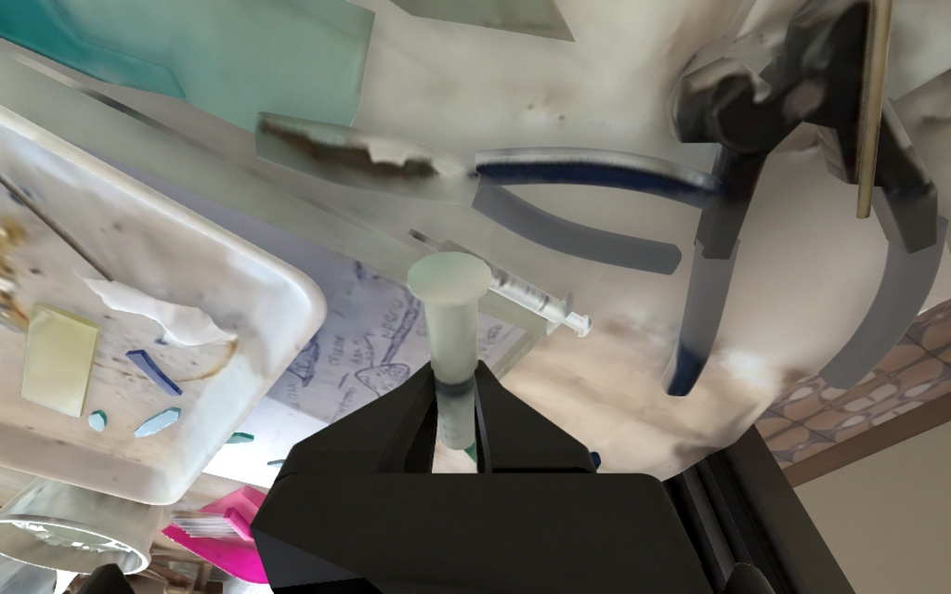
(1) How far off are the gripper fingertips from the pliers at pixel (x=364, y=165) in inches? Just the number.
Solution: 3.2
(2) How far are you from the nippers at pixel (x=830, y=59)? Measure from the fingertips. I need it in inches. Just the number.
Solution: 6.1
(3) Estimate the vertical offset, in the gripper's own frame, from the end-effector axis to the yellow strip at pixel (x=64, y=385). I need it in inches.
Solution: down by 2.0
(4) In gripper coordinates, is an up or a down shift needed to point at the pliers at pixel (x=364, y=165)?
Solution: up
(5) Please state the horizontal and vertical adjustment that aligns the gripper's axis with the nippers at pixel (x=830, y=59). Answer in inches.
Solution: right by 4.5, up by 4.1
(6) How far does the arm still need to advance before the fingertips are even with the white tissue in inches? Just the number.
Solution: 1.8
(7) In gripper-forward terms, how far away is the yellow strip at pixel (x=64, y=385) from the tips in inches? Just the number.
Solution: 2.3
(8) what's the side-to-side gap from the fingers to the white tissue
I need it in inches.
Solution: left by 5.3
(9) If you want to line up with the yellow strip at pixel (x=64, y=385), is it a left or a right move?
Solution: left
